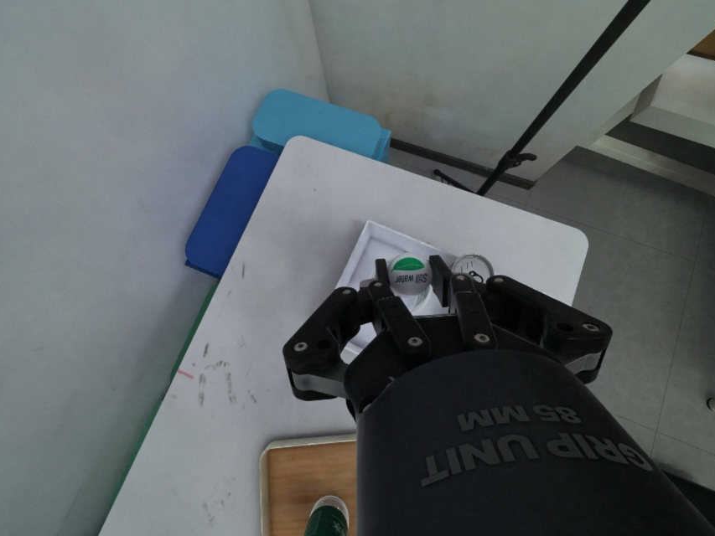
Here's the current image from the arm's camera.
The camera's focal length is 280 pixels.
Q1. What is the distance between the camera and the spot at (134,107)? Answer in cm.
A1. about 40.8 centimetres

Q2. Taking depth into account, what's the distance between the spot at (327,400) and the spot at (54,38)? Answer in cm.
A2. about 57.7 centimetres

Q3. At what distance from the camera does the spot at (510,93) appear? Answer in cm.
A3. about 72.9 centimetres

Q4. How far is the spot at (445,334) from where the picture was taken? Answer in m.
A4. about 0.122 metres

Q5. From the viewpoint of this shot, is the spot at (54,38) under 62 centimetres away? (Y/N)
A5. Y

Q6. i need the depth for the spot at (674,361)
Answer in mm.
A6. about 934 millimetres

